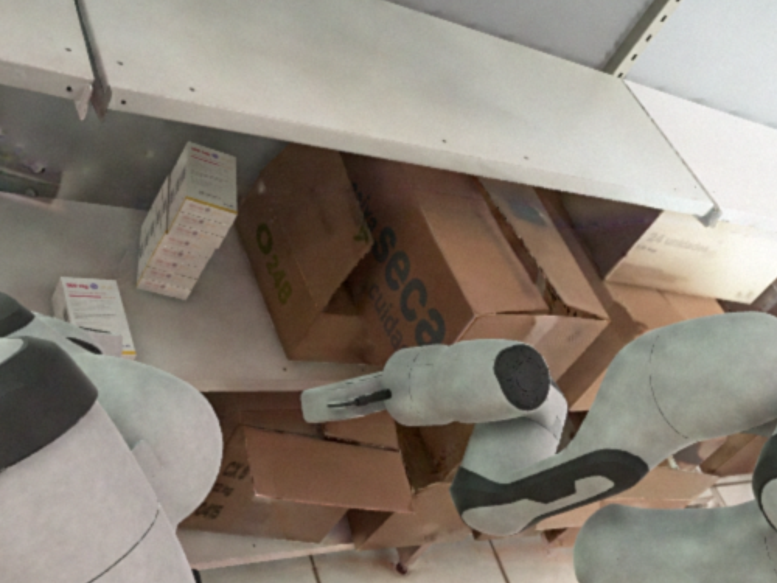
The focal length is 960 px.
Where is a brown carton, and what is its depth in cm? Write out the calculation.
Pixel: (286, 237)
Endpoints: (275, 157), (354, 363)
Size in the image = sqrt((354 - 275)**2 + (363 - 157)**2) = 221 px
True size ~ 34.3 cm
Depth = focal length * true size / size in the image = 960 * 34.3 / 221 = 149.0 cm
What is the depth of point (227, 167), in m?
1.36
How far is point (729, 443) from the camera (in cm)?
282.9
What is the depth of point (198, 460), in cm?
54.5
